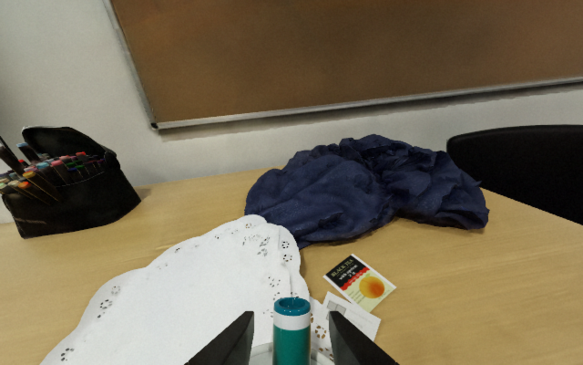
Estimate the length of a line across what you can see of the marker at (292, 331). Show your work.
Real span ≈ 1.8 cm
Opposite edges: (272, 331), (310, 331)
Apparent span = 310 - 272 = 38 px
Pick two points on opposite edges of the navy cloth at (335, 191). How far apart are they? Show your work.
Real span ≈ 47.3 cm
Opposite edges: (246, 202), (470, 176)
Apparent span = √((470 - 246)² + (202 - 176)²) = 226 px
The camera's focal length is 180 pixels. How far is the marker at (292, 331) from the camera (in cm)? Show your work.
Depth = focal length · real span / apparent span = 180 · 1.8 / 38 = 8.5 cm
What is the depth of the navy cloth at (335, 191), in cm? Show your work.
Depth = focal length · real span / apparent span = 180 · 47.3 / 226 = 37.7 cm
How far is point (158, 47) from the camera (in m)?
0.527
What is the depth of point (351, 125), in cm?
70.9
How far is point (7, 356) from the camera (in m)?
0.190
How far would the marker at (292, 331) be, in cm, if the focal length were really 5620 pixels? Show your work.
Depth = focal length · real span / apparent span = 5620 · 1.8 / 38 = 266.2 cm
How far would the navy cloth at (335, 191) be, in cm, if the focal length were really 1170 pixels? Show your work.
Depth = focal length · real span / apparent span = 1170 · 47.3 / 226 = 244.9 cm
